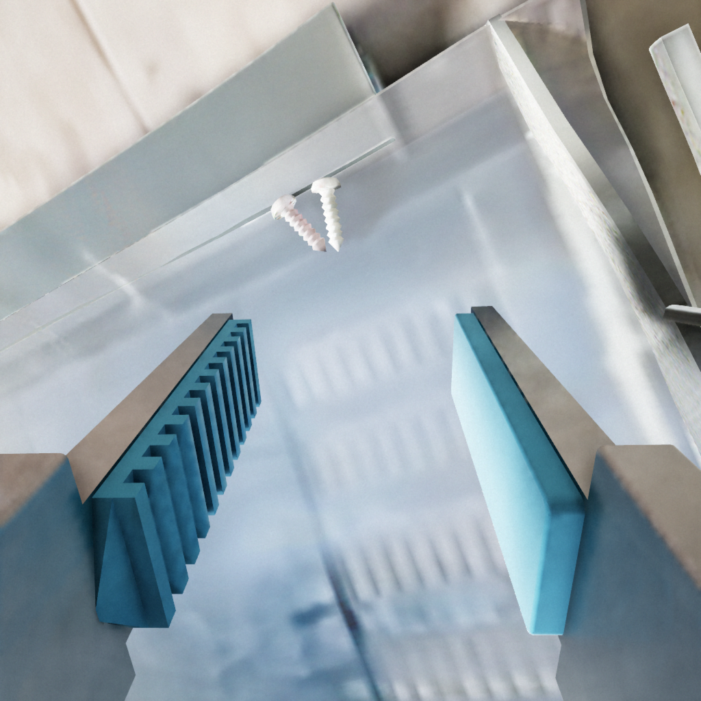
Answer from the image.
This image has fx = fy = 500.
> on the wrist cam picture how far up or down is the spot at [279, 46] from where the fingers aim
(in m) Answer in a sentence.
According to the wrist camera, the spot at [279, 46] sits relative to the claw's center line at 0.05 meters up.
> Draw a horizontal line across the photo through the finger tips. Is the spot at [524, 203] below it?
No.
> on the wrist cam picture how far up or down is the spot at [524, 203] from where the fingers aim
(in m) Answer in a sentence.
According to the wrist camera, the spot at [524, 203] sits relative to the claw's center line at 0.02 meters up.
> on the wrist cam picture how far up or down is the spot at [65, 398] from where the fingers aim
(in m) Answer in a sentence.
According to the wrist camera, the spot at [65, 398] sits relative to the claw's center line at 0.04 meters down.
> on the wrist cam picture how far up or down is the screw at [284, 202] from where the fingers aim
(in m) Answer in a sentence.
According to the wrist camera, the screw at [284, 202] sits relative to the claw's center line at 0.02 meters up.
